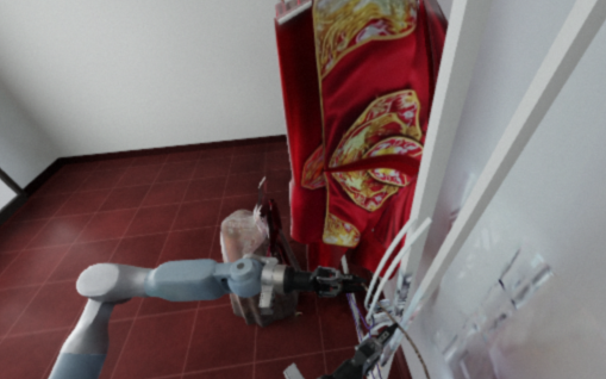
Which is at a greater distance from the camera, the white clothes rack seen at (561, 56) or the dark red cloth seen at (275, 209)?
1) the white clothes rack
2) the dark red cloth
2)
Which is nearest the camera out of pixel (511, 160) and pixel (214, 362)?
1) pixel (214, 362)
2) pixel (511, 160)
2)
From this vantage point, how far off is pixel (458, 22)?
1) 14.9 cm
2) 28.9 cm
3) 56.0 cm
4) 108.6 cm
2)
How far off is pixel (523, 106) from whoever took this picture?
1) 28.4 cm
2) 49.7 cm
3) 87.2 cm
1)
